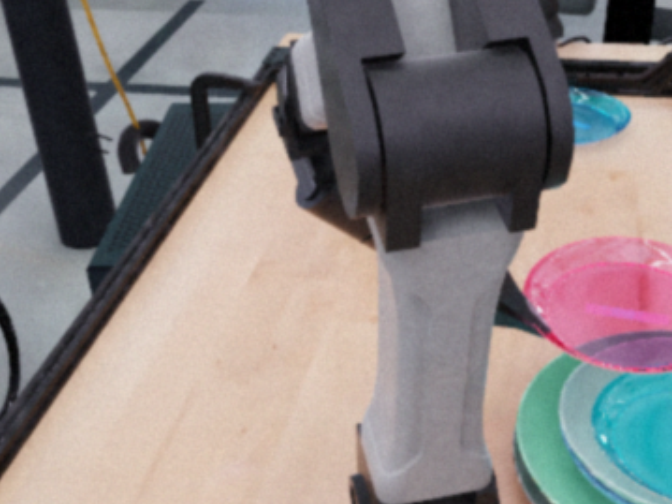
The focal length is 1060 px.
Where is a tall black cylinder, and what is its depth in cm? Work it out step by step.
Position in the image: (34, 34)
Edges: (13, 51), (76, 35)
Size in the image = √((76 - 13)² + (51 - 35)²) = 65 px
Actual size ≈ 14.8 cm
Depth = focal length · actual size / size in the image = 1060 · 14.8 / 65 = 241.4 cm
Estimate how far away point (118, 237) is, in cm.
165.8
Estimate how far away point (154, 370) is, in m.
0.942
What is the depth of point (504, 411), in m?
0.872
